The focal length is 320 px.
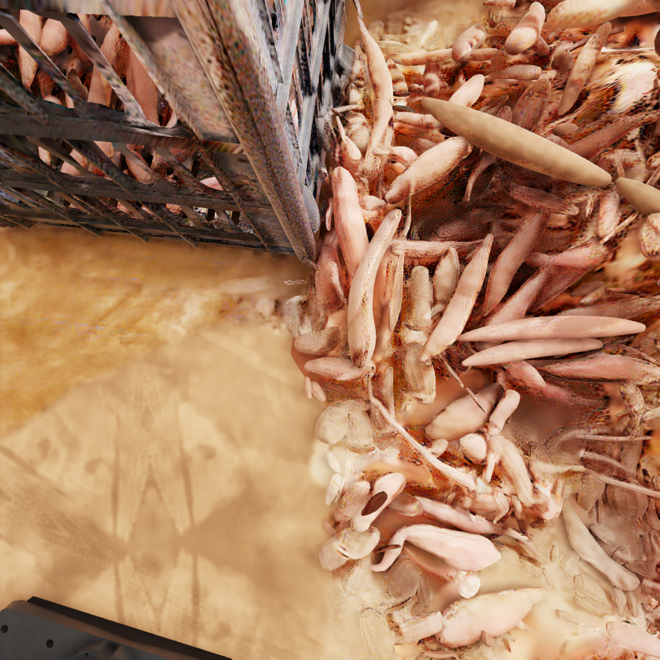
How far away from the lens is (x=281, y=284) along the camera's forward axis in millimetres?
295

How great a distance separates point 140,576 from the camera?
0.889 ft

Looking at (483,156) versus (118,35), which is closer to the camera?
(483,156)

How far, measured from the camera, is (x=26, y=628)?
0.831 feet

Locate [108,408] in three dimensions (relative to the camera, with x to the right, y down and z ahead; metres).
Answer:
(-0.201, 0.072, 0.291)

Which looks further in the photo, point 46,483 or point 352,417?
point 46,483

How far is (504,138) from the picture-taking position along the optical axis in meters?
0.211

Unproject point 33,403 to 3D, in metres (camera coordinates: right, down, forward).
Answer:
(-0.274, 0.068, 0.297)

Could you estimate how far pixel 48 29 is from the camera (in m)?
0.265

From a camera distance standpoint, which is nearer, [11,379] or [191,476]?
[191,476]

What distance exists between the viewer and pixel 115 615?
26.8 cm

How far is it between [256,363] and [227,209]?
133mm

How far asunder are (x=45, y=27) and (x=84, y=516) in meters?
0.414

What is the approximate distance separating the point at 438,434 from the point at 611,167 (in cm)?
21.3

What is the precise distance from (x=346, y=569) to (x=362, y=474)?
0.246 feet

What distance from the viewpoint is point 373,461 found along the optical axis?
0.269 meters

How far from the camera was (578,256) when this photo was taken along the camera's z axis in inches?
8.50

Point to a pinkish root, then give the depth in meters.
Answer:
(590,329), 0.210 meters
